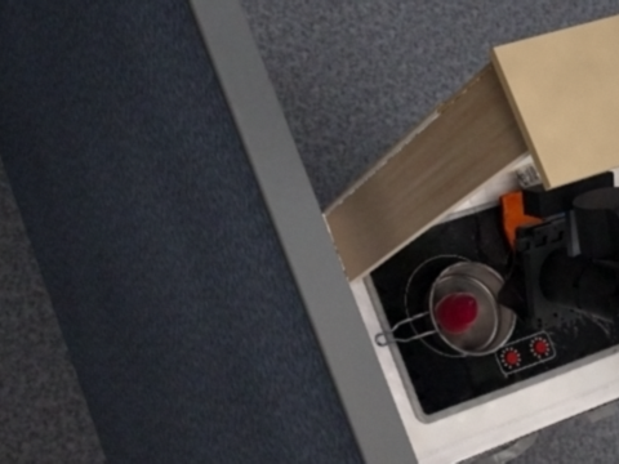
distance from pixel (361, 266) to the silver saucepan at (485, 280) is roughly 0.15 m
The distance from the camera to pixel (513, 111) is 1.04 m.
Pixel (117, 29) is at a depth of 1.38 m.
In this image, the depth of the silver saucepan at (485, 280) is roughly 1.46 m.
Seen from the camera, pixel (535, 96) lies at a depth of 1.04 m.
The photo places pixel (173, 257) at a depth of 1.42 m.
